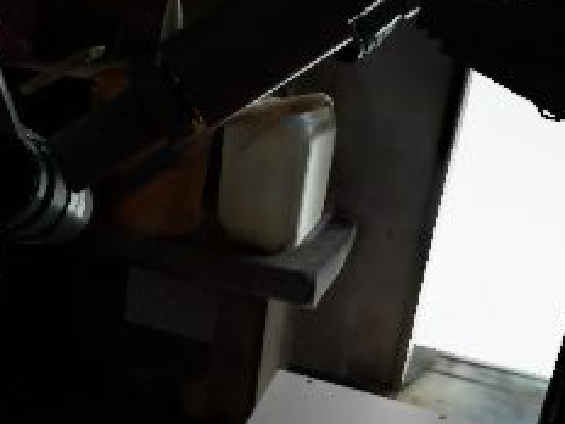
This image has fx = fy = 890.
- the white plastic jerrycan at pixel x=276, y=193 camera depth (feet): 6.2
- the point at x=203, y=96 camera depth (feet): 2.0
- the point at x=10, y=322 camera depth (feet): 7.2
- the point at x=546, y=6 camera depth (feet): 3.1
- the point at x=276, y=408 camera depth (feet): 4.8
- the point at x=439, y=6 camera depth (feet): 3.2
- the point at x=376, y=28/the point at x=45, y=42 farther from lens: point at x=45, y=42
- direct distance the point at x=546, y=6–the white plastic jerrycan at pixel x=276, y=193 (feet): 3.3
